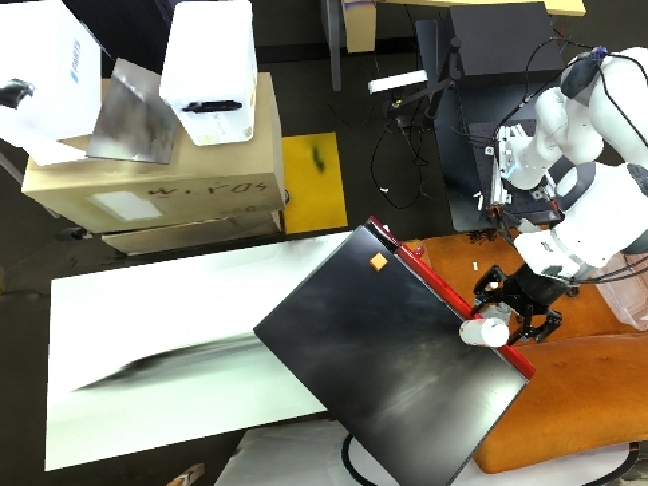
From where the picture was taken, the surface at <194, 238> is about 7 ft away.
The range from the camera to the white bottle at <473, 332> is 2 ft.
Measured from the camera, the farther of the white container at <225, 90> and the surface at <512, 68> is the surface at <512, 68>.
